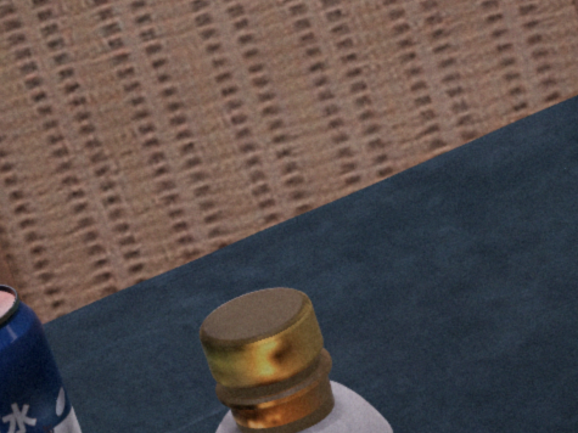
Query: From the camera, how far is the point at x=62, y=274? In metres, please. Just the number.
Result: 2.05
Query: Can you tell how far the point at x=37, y=395 is from the camera? In metres, please. Just the number.
Result: 1.29
Query: Is the point at x=184, y=107 more than 1 meter from where the picture was taken?
Result: Yes
Query: Camera-to-point at x=223, y=161 range? In metres, please. Just the number.
Result: 2.02
